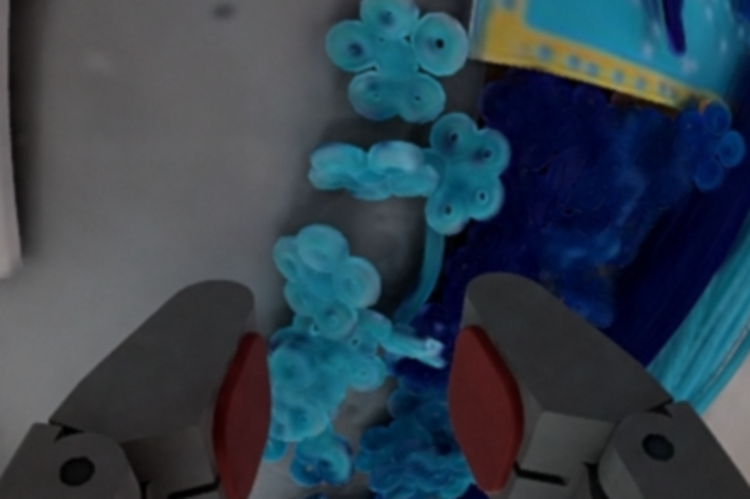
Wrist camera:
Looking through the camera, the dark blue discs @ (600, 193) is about 16.0 cm away.
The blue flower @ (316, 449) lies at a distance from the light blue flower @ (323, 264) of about 7.1 cm.
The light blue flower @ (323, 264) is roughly 3.1 cm across.
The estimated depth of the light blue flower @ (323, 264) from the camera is 14.3 cm.
